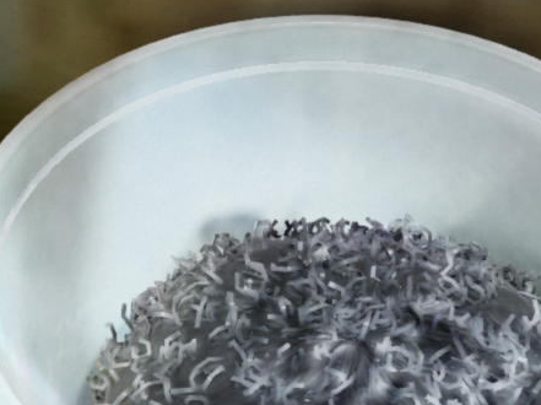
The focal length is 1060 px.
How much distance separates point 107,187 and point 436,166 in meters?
0.064

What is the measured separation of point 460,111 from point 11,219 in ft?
0.278

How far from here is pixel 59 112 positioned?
177 mm

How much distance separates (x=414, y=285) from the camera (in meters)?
0.165

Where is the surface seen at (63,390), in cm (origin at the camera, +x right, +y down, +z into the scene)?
(-3.7, 3.4, 18.9)

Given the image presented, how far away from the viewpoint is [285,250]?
0.179 m

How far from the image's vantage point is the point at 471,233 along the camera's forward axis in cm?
21.2

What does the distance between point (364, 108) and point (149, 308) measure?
2.45 inches

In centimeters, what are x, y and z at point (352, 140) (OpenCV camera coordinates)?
(1.6, -1.2, 21.0)

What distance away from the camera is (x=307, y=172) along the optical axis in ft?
0.707

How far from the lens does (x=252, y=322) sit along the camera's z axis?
164 millimetres

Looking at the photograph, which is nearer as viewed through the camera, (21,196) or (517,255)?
(21,196)

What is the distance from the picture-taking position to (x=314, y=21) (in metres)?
0.195

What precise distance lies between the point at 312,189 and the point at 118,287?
0.045 metres

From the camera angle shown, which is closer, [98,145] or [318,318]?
[318,318]

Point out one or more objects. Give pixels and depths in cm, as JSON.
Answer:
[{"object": "steel wool scourer", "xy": [400, 395], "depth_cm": 15.0}]

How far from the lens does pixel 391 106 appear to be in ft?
0.670
